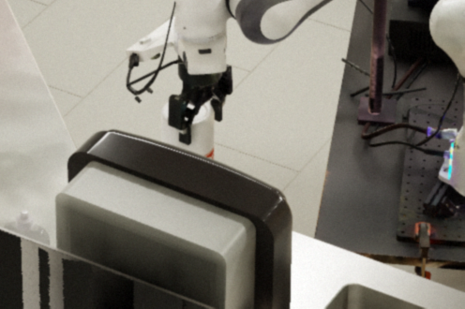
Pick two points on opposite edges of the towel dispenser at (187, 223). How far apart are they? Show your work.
Real span ≈ 34.5 cm
Edges: (67, 178), (291, 263)
Apparent span = √((291 - 67)² + (263 - 178)²) = 240 px
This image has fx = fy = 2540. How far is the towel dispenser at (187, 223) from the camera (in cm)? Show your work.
Distance from the camera = focal length · real span / apparent span = 2540 · 34.5 / 240 = 365.1 cm
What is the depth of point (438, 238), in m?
4.62
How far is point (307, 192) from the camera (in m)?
5.93
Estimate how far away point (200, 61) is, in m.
4.18
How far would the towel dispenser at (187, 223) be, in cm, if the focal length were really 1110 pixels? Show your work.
Distance from the camera = focal length · real span / apparent span = 1110 · 34.5 / 240 = 159.6 cm
